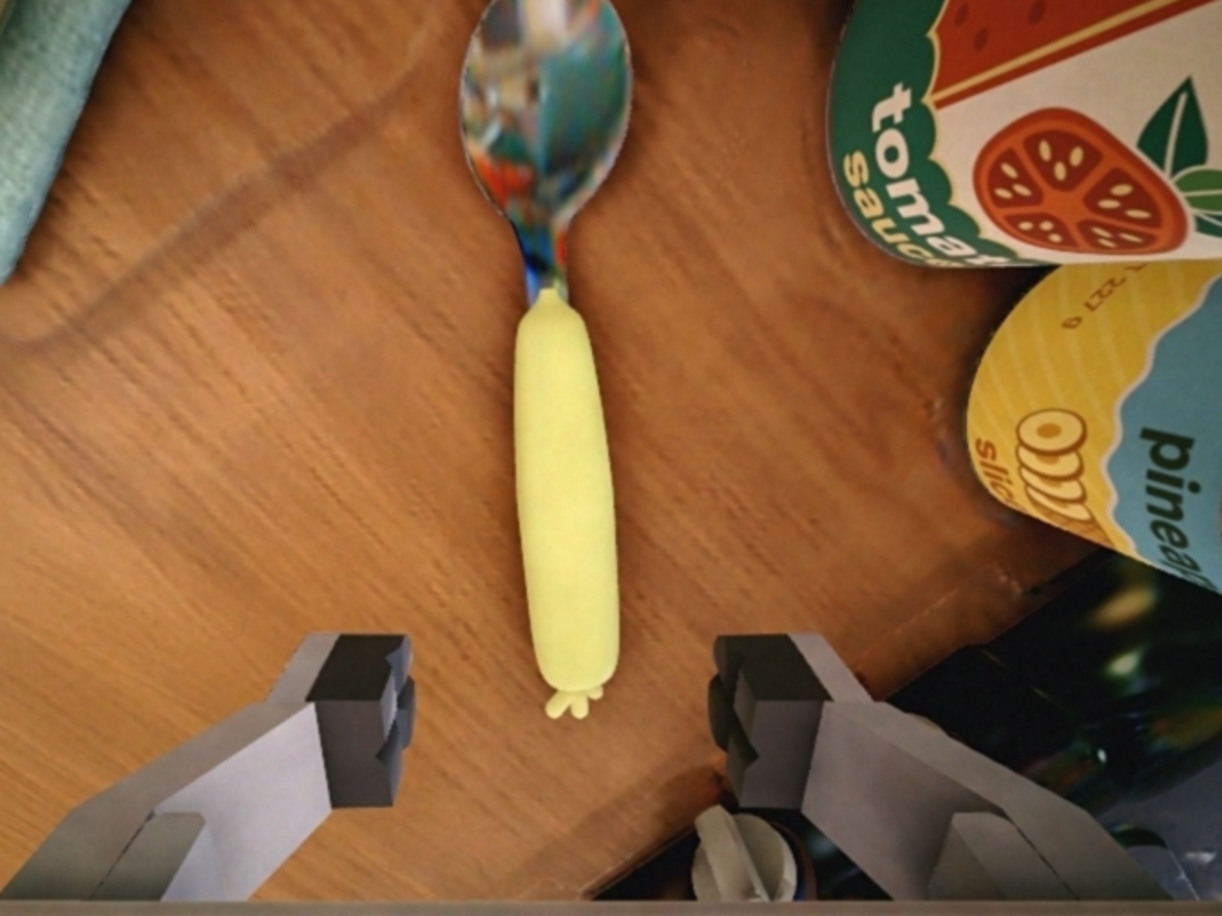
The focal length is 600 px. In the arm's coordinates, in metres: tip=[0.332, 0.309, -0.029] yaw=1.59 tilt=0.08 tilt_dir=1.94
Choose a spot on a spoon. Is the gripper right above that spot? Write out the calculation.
Spoon: pixel (538, 171)
Spot straight below the gripper: (541, 559)
Gap right in the picture ≈ 0.000 m
Gap up in the picture ≈ 0.077 m
Picture right, in the arm's axes = (cos(yaw), sin(yaw)) = (cos(1.59), sin(1.59)) = (-0.019, 1.000)
Picture up, in the arm's axes = (-sin(yaw), cos(yaw)) = (-1.000, -0.019)
Move = gap right × picture right + gap up × picture up = 0.000 × (-0.019, 1.000) + 0.077 × (-1.000, -0.019) = (-0.077, -0.001) m
Goal = tip + move = (0.332, 0.309) + (-0.077, -0.001) = (0.255, 0.308) m
Length of the move = √((-0.077)² + (-0.001)²) = 0.077 m
Lined up (within 0.02 m)? 0.077 ≥ 0.02, so no
